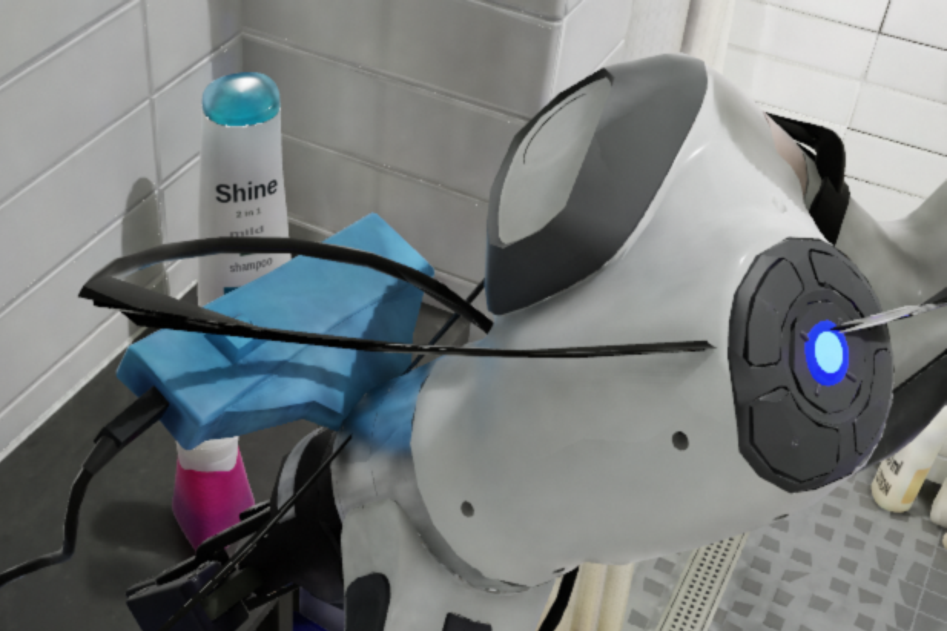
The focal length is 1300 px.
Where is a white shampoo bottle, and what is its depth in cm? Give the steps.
Position in the image: (244, 161)
Edge pixels: (199, 156), (282, 154)
Apparent size = sqrt((282 - 199)**2 + (156 - 154)**2) = 83 px
Actual size ~ 5.5 cm
Depth = focal length * actual size / apparent size = 1300 * 5.5 / 83 = 86.1 cm
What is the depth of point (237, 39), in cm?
96.3
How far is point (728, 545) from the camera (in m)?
2.089
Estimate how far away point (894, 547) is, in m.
2.101
